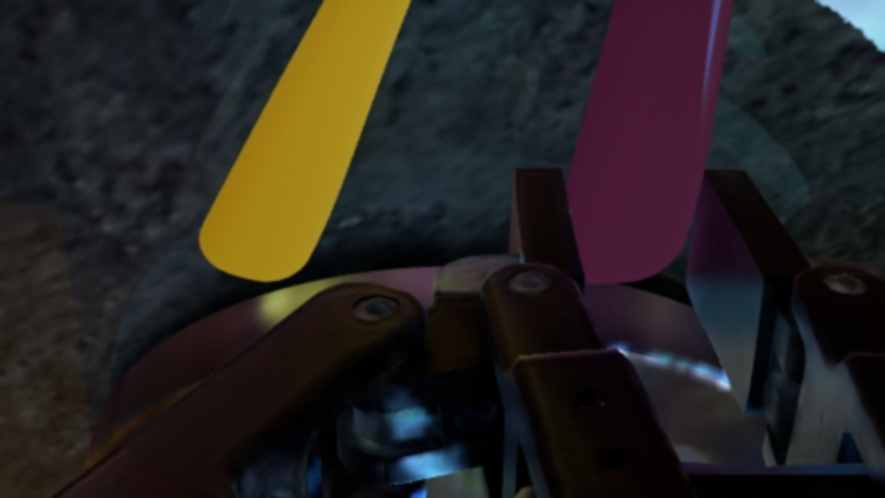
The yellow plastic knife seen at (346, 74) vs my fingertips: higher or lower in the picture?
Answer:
Higher
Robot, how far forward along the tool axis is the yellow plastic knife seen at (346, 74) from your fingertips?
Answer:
Around 0.016 m
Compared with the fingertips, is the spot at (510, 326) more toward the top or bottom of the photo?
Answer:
Bottom
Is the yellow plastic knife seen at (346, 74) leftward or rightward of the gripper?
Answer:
Left
